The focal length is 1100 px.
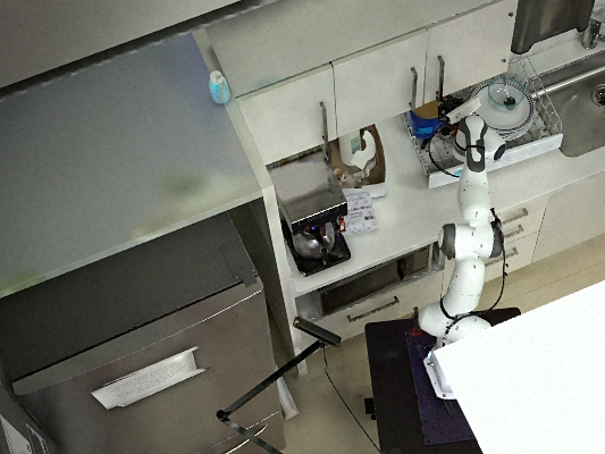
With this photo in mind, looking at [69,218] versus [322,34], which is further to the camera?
[322,34]

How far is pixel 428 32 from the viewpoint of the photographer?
3691 mm

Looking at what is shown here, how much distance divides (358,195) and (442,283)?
736 millimetres

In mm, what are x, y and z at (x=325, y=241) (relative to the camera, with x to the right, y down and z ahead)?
(87, 55, 4249)

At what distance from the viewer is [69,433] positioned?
362.1 centimetres

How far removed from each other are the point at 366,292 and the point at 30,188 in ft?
5.37

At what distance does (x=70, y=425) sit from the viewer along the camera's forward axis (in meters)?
3.57

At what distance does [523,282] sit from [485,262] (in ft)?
1.27

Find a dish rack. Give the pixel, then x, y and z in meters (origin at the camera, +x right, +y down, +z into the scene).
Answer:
(513,158), at (0.843, -0.274, 4.401)

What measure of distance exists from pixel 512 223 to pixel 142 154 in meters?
1.77

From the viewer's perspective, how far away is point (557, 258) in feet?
17.10

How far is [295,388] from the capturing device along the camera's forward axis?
501.4cm

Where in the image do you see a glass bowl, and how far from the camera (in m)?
(519, 95), 4.496 m

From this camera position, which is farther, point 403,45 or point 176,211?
point 403,45

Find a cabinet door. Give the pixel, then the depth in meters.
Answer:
(278, 131), 3.840 meters

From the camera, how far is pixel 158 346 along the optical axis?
3325 mm

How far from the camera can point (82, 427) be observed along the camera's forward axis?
11.869 ft

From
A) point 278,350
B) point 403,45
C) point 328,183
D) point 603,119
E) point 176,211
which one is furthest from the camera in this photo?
point 278,350

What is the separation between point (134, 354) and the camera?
329.9cm

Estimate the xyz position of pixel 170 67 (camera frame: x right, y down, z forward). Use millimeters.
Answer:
(-438, -531, 3674)
